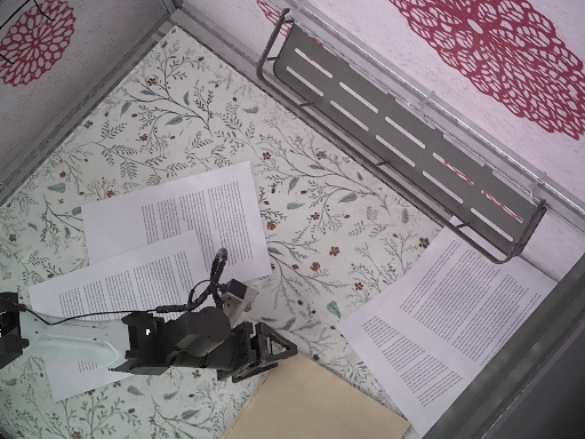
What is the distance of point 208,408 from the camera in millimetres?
2610

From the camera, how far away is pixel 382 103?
2.34m

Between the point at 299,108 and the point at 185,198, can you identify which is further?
the point at 185,198

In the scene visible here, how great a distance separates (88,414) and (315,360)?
0.38 m

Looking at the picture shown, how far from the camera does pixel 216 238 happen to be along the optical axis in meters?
2.72

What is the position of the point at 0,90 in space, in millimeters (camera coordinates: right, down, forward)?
(-486, -214, 2750)

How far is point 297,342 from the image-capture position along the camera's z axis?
2622 millimetres

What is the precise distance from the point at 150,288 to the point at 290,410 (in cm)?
32.5

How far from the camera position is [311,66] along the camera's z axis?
7.861ft

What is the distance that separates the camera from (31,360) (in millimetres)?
2703

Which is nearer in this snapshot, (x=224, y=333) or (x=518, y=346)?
(x=518, y=346)

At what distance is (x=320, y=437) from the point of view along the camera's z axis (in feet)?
8.35

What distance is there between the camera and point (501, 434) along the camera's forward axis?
135.7 cm

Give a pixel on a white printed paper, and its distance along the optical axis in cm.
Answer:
(427,377), 255.5 cm

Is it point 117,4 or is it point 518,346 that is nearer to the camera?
point 518,346

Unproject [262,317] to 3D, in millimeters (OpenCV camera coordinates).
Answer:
(-49, 157, 2650)

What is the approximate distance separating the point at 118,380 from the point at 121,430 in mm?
83

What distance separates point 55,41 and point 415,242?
0.70 m
